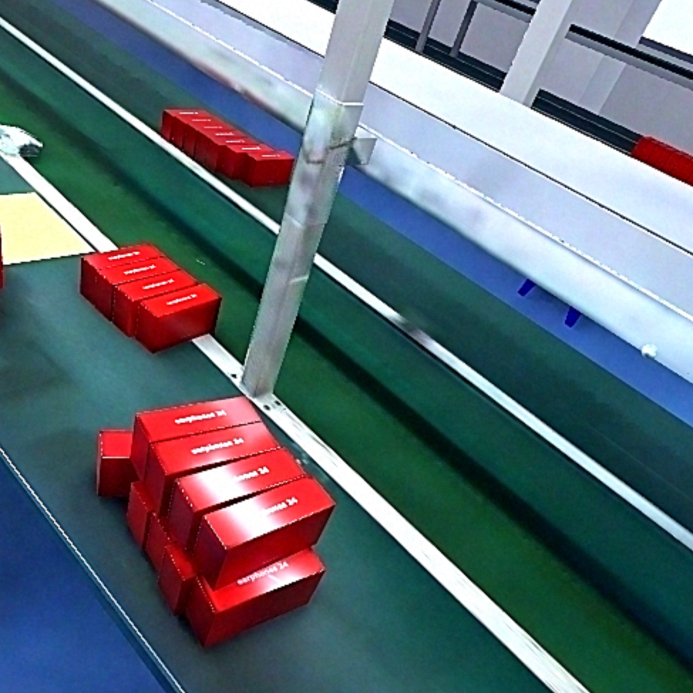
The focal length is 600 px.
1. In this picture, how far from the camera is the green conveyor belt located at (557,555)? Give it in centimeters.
78.5 cm.
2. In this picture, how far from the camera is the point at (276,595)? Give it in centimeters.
53.0 cm.
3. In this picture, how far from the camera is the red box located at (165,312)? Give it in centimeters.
81.9 cm.
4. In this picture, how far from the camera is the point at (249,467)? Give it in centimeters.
54.9 cm.
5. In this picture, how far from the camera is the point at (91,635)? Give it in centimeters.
104.0 cm.
